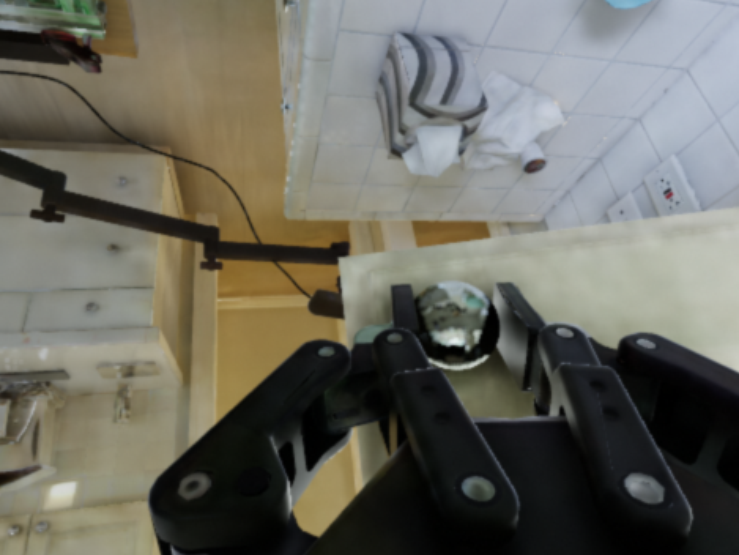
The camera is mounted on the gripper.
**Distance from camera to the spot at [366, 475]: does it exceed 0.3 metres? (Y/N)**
N

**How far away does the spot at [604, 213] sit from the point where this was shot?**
0.96 metres

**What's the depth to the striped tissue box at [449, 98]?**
0.60 metres

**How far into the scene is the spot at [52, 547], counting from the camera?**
1.55 metres

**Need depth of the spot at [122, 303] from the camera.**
1.64 metres

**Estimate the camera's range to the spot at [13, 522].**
1.55 metres

